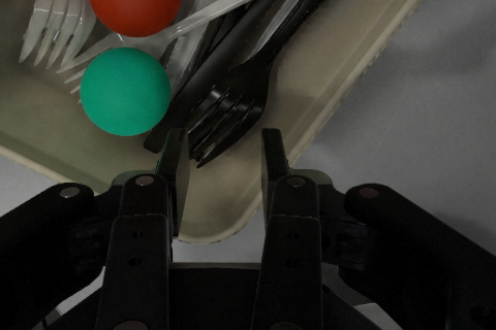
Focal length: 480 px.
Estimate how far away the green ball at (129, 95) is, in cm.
20.6
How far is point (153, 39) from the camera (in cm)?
22.3
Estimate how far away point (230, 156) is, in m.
0.245
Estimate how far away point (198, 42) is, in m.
0.224
